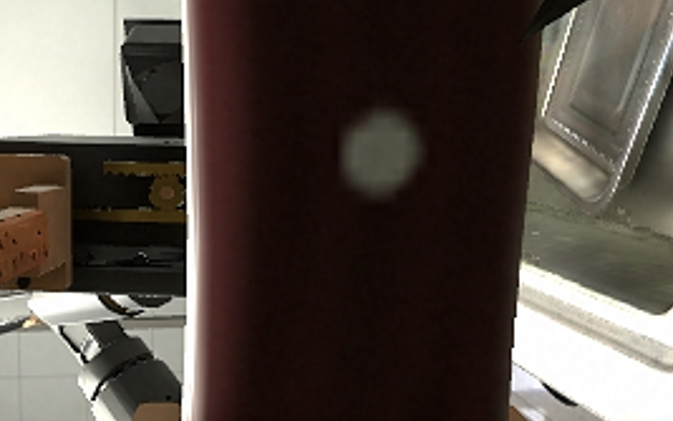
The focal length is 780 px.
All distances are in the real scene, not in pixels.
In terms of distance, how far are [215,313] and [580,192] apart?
732 millimetres

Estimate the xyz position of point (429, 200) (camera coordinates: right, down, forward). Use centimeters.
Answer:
(0.6, -0.1, 5.4)

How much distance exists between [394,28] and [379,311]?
1.9 cm

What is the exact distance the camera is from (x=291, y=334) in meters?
0.05

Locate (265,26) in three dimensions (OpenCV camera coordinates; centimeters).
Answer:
(-0.4, -1.1, 4.9)

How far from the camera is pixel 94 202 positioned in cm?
22.2

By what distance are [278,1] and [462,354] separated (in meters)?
0.03

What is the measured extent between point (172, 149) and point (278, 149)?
0.18 metres

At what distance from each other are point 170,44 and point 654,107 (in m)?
0.58

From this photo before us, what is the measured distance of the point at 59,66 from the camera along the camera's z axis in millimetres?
1243

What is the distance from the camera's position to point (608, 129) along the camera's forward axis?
761mm

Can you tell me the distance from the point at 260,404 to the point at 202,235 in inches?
0.49

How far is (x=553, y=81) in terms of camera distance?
0.84 metres

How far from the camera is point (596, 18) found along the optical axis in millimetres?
782

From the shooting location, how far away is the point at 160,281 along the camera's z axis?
225 mm

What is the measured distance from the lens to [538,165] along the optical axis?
2.647 ft

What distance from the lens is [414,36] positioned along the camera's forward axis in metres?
0.05

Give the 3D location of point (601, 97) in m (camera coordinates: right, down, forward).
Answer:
(0.242, -0.104, 0.773)
